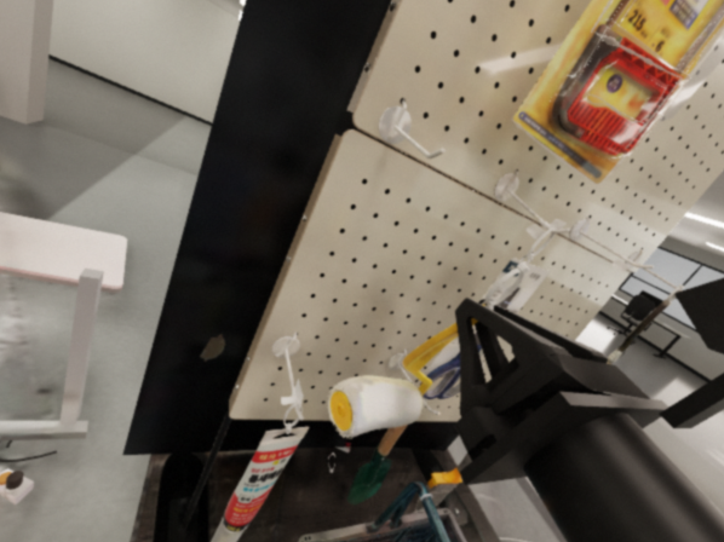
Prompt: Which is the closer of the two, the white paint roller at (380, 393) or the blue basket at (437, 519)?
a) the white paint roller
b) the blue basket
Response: a) the white paint roller

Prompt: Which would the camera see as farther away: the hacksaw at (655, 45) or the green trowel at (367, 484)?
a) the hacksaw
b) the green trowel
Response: b) the green trowel

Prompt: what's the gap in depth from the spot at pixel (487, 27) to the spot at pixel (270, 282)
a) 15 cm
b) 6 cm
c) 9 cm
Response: a) 15 cm

